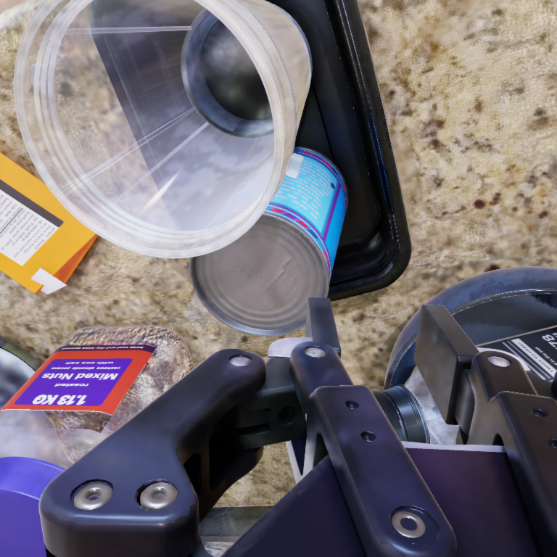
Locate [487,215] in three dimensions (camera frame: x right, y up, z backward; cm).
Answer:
(13.8, 4.2, -33.3)

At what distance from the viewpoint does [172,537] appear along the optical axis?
7.4 cm

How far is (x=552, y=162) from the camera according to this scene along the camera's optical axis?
309 mm

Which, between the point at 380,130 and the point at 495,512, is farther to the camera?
the point at 380,130

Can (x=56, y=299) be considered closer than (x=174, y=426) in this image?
No

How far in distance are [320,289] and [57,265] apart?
0.233 metres

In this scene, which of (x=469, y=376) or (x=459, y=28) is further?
(x=459, y=28)

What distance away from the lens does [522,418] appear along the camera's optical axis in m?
0.093

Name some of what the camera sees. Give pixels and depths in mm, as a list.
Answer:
- clear plastic container (226, 104): 323 mm

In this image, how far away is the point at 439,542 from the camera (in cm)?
6.6

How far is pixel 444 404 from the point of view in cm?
14.0

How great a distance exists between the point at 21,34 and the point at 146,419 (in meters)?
0.339

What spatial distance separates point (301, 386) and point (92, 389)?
0.296 m

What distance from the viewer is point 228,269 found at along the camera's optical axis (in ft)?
0.855

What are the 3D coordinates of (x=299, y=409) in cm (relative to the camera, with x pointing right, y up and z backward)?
(0.5, -3.2, -12.2)

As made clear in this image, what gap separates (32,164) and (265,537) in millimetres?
382

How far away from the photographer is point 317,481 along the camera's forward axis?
86 mm

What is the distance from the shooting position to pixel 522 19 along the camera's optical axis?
0.903 ft
